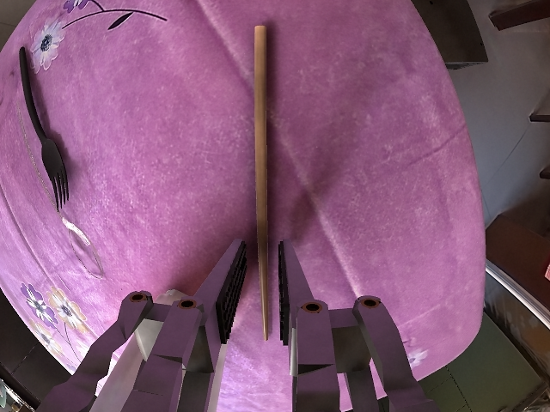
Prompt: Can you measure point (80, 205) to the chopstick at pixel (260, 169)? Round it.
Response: Approximately 15 centimetres

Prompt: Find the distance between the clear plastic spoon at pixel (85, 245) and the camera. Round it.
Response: Approximately 16 centimetres

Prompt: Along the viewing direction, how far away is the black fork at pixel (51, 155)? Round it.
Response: Approximately 13 centimetres

